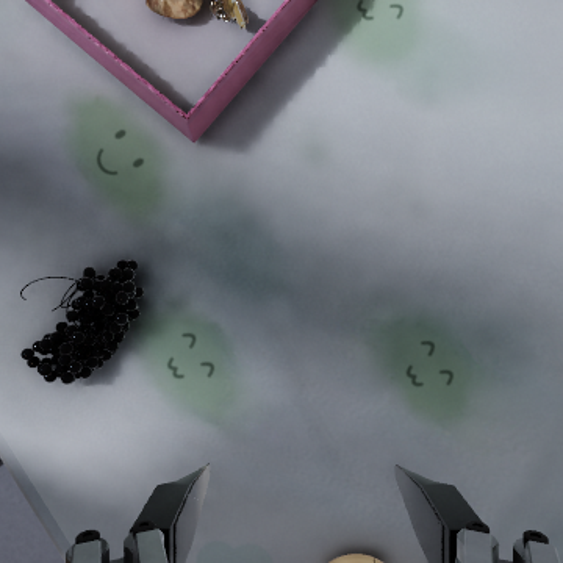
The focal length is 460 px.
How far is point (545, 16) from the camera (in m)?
0.245
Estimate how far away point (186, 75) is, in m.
0.243
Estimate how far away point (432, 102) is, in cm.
24.5
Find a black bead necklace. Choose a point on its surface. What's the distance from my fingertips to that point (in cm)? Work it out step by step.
Where the fingertips would meet: pixel (302, 467), depth ~ 18.8 cm
Black bead necklace: pixel (86, 304), depth ~ 22.4 cm
Ahead = object depth - fingertip depth = 22.4 - 18.8 = 3.6 cm
Right of the fingertips ~ -10.3 cm
Down from the fingertips ~ -6.5 cm
Straight-line distance = sqrt(ahead**2 + right**2 + down**2) = sqrt(3.6**2 + (-10.3)**2 + (-6.5)**2) = 12.7 cm
